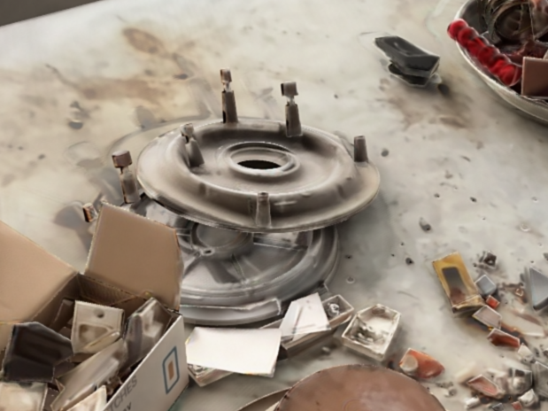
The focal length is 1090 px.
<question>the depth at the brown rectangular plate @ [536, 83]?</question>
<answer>82.4 cm.</answer>
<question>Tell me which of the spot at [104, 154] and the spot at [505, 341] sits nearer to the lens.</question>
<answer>The spot at [505, 341].</answer>
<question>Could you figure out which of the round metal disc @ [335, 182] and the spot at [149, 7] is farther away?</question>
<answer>The spot at [149, 7].</answer>
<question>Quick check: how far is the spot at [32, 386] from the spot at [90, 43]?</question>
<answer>44.1 cm.</answer>
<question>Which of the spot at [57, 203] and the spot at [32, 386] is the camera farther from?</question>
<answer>The spot at [57, 203].</answer>
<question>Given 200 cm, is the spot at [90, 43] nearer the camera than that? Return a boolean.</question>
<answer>True</answer>
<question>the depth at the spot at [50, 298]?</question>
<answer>60.1 cm.</answer>
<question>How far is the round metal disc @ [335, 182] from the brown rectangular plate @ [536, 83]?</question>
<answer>19.7 cm.</answer>
